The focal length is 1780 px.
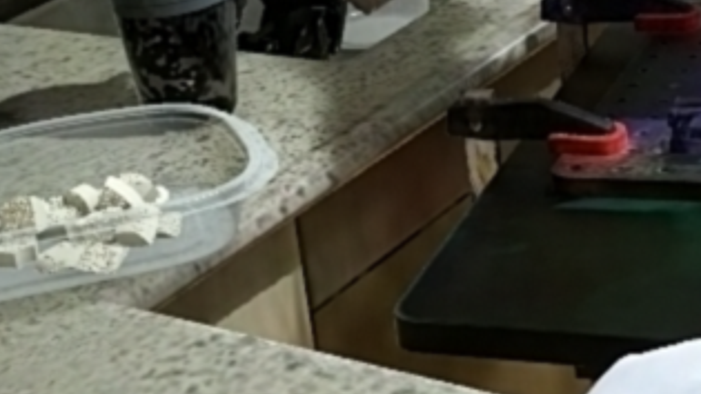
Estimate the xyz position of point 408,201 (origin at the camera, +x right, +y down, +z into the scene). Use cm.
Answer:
(3.9, 0.3, 119.1)

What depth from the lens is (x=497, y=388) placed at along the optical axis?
4.357 ft

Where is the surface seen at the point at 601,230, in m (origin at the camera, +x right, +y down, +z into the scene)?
(0.134, 0.018, 0.949)

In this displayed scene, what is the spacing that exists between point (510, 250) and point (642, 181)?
0.291 ft

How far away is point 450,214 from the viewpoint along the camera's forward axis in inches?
48.73

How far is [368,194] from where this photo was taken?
1150mm

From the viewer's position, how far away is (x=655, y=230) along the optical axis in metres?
0.940

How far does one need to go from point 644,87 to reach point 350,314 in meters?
0.237

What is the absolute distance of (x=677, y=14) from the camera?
1188 millimetres

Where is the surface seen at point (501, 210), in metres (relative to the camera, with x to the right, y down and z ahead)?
(0.084, 0.008, 0.990)

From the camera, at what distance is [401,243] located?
119.7 centimetres

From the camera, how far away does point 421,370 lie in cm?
123.5

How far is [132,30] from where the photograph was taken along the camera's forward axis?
111.0 centimetres

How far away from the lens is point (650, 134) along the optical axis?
3.373ft
